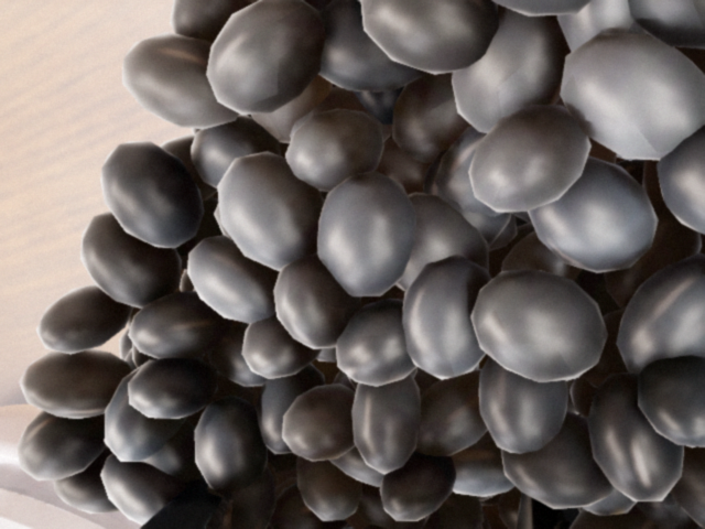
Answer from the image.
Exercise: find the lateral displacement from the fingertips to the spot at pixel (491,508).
1.5 centimeters to the right.
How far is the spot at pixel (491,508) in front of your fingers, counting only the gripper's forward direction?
0.8 centimeters.
